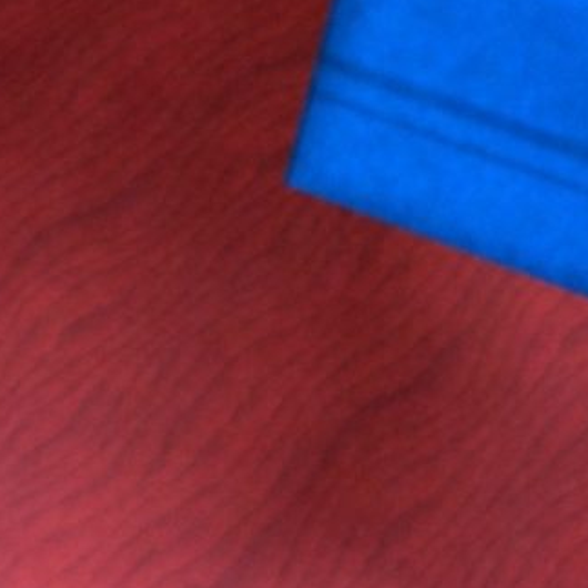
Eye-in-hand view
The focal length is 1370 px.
[INFO] the spot at pixel [334, 317] camera depth: 12 in.
[INFO] the spot at pixel [452, 192]/the spot at pixel [102, 472] closer to camera: The spot at pixel [452, 192].
[INFO] closest between the spot at pixel [40, 19] and the spot at pixel [574, 93]: The spot at pixel [574, 93].
